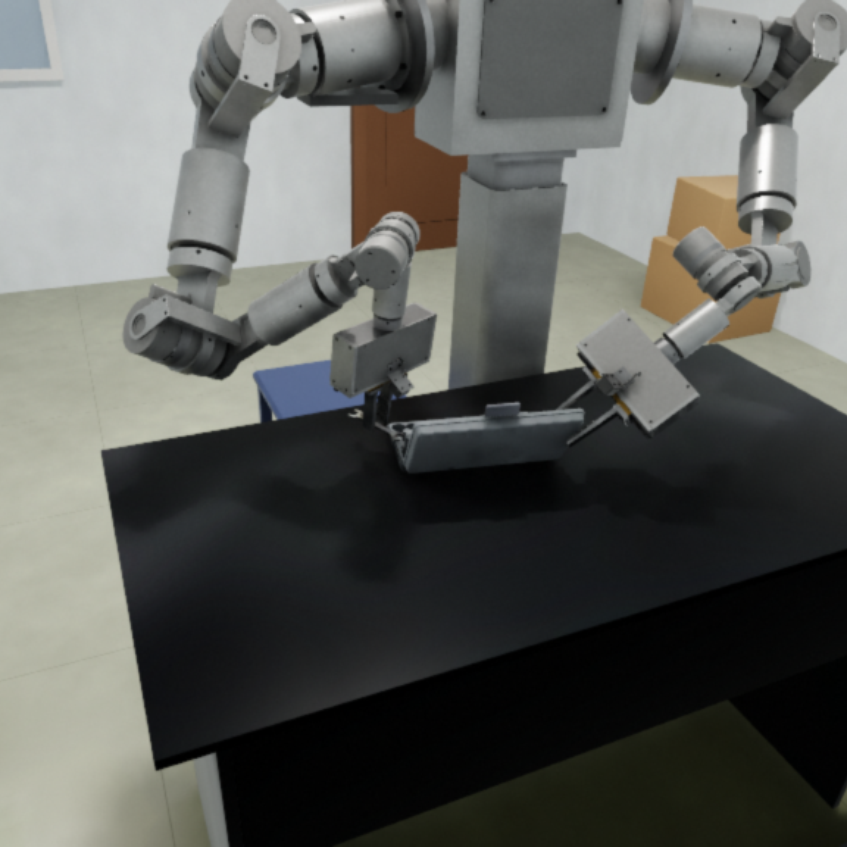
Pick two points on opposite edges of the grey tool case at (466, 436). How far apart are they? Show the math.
True span ~ 28.8 cm
Endpoints: (392, 444), (580, 426)
Span in pixels = sqrt((580 - 392)**2 + (444 - 426)**2) = 189 px
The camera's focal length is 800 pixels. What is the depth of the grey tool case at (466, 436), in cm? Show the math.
Depth = focal length * true span / span in pixels = 800 * 28.8 / 189 = 121.9 cm
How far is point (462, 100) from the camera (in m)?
1.260
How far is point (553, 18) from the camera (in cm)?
124.3
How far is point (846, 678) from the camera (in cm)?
144.5
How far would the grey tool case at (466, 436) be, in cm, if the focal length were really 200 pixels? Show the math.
Depth = focal length * true span / span in pixels = 200 * 28.8 / 189 = 30.5 cm
